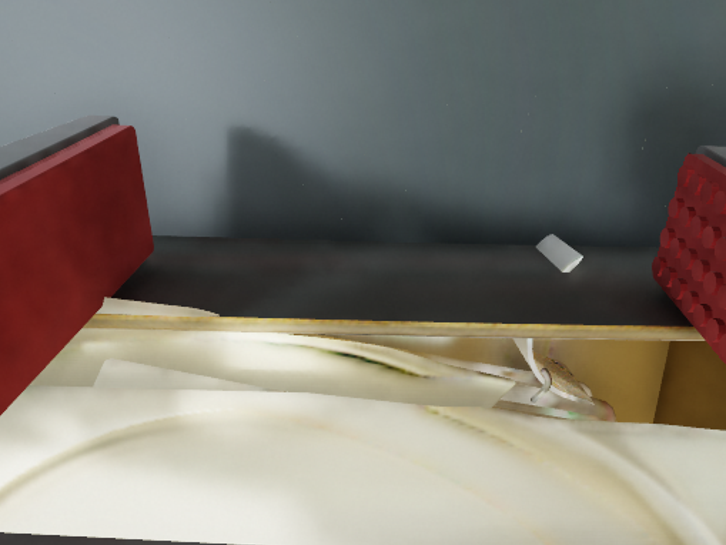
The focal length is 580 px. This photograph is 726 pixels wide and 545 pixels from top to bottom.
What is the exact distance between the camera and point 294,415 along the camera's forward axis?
0.256 feet

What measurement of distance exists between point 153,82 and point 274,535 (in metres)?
0.091

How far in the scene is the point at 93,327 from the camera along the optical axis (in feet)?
0.274

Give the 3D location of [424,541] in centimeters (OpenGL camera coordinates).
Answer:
(0.9, -3.9, -8.4)

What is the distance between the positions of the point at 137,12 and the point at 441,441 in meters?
0.100

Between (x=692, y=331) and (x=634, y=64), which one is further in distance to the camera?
(x=634, y=64)

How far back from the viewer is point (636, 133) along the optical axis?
12.3cm

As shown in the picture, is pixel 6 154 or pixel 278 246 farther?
pixel 278 246

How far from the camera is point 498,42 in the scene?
0.118 meters

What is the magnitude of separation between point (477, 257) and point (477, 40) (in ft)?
0.146

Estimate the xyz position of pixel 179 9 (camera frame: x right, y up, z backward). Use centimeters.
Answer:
(-3.6, 5.2, -11.6)

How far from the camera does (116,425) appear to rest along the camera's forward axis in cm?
8.0

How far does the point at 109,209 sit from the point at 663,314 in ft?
0.279

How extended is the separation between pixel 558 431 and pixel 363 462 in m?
0.027

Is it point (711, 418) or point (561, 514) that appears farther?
point (711, 418)

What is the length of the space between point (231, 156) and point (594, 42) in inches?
3.13

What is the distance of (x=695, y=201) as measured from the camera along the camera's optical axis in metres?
0.083

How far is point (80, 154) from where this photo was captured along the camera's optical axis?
7.6cm

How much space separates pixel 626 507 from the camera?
8.1 cm

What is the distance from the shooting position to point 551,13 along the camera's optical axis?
0.116 meters

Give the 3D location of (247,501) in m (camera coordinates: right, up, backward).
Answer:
(-0.016, -0.033, -0.083)
